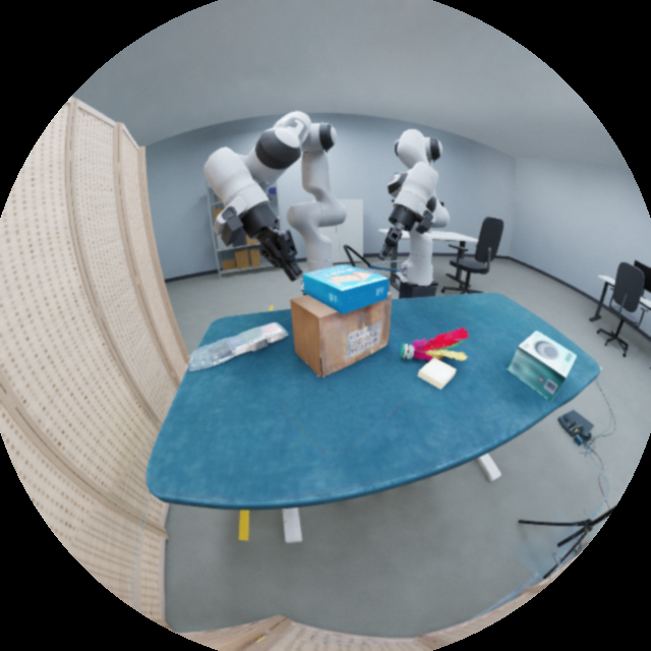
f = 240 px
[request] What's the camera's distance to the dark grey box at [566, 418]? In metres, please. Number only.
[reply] 0.916
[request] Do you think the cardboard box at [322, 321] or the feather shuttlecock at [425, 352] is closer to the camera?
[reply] cardboard box
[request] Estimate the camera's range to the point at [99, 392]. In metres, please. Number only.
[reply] 0.542
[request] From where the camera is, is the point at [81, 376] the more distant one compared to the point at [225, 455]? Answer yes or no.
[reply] Yes
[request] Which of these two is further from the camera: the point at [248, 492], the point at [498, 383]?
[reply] point at [498, 383]
